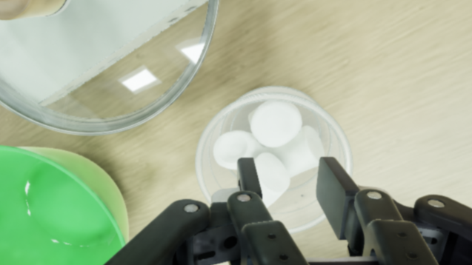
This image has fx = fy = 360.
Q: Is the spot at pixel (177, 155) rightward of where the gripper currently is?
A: No
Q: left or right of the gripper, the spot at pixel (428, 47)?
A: From what I can see, right.
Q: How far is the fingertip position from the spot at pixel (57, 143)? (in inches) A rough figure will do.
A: I'd put it at 8 inches.
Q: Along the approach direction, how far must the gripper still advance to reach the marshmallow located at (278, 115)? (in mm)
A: Close to 40 millimetres.
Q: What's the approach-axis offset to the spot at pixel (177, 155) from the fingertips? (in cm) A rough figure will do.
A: 11 centimetres ahead.
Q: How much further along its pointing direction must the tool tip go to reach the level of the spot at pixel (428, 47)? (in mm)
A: Close to 84 millimetres.
